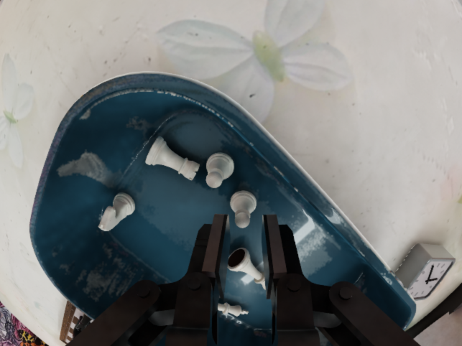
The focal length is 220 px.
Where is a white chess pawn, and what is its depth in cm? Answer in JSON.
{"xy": [240, 207], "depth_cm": 12.5}
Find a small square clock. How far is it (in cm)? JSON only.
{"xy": [422, 276], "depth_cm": 14.3}
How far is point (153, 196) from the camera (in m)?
0.136
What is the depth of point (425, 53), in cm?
10.8
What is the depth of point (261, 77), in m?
0.118
